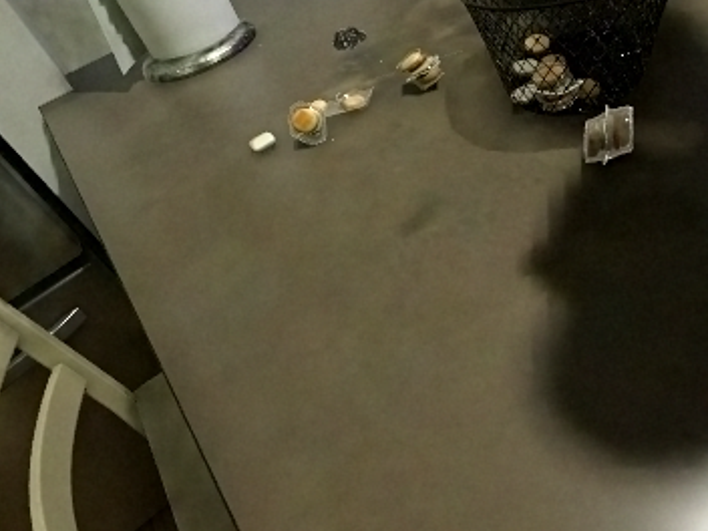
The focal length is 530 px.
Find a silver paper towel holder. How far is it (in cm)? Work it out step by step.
Pixel: (198, 65)
Opposite edges: (144, 74), (255, 33)
Size in pixels = sqrt((255 - 144)^2 + (74 - 33)^2) = 118 px
Real size ≈ 16.6 cm
Distance = focal length * real size / size in pixels = 530 * 16.6 / 118 = 74.6 cm
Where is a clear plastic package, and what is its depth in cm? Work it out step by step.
Pixel: (602, 133)
Opposite edges: (608, 107), (608, 158)
Size in pixels = 158 - 107 = 51 px
Real size ≈ 3.6 cm
Distance = focal length * real size / size in pixels = 530 * 3.6 / 51 = 37.4 cm
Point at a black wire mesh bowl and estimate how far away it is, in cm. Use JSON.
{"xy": [584, 33], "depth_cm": 51.8}
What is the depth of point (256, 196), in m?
0.466
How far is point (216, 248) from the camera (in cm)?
42.4
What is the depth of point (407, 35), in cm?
64.1
